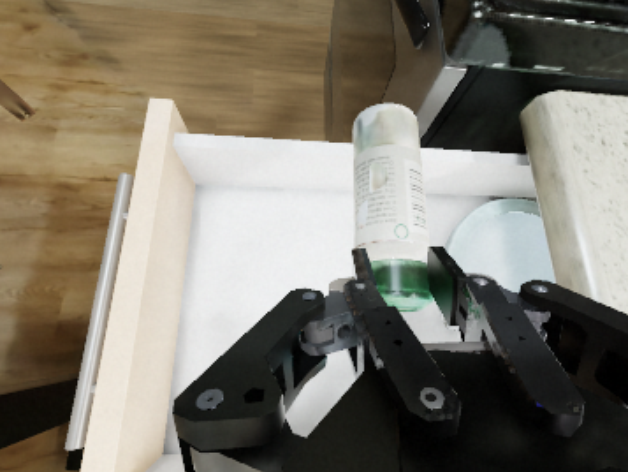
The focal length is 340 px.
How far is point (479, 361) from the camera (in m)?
0.089
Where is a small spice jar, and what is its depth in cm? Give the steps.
Position in the image: (396, 206)
Opposite edges: (353, 182), (423, 181)
Apparent size = sqrt((423 - 353)^2 + (182 - 181)^2) = 70 px
Real size ≈ 3.8 cm
Depth = focal length * real size / apparent size = 340 * 3.8 / 70 = 18.5 cm
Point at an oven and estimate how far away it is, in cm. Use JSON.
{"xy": [410, 73], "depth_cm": 33.5}
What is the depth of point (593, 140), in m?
0.273
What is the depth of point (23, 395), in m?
0.527
